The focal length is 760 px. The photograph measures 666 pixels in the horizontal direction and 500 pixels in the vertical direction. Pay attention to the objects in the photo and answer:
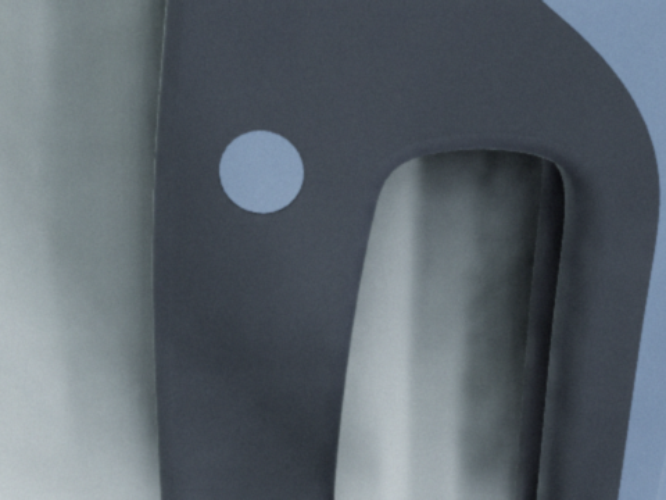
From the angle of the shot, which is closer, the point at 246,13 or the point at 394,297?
the point at 246,13

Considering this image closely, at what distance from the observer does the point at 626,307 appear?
0.260 ft

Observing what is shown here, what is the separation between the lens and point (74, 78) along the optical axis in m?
0.09

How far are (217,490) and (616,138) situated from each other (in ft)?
0.19

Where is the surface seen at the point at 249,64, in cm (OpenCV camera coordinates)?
(-0.8, -1.7, 7.1)

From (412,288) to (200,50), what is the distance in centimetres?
4.1

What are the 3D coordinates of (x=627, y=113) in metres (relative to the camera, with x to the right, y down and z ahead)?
(0.028, -0.013, 0.073)

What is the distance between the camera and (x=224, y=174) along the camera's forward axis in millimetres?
74

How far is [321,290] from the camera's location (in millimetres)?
78

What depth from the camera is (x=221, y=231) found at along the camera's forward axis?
0.08m

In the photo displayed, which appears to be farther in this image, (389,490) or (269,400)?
(389,490)

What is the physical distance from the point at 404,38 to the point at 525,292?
0.04 meters

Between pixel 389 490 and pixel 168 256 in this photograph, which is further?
pixel 389 490

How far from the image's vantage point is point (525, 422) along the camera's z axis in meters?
0.10

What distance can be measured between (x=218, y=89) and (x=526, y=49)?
29 millimetres

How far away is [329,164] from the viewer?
74 mm

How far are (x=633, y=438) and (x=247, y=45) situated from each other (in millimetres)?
59

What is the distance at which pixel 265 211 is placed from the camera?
2.97 inches

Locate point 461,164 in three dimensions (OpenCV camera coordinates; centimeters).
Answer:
(1.5, -1.0, 9.0)

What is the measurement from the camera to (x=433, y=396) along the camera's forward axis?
10.1cm

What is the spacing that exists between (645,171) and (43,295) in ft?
0.23
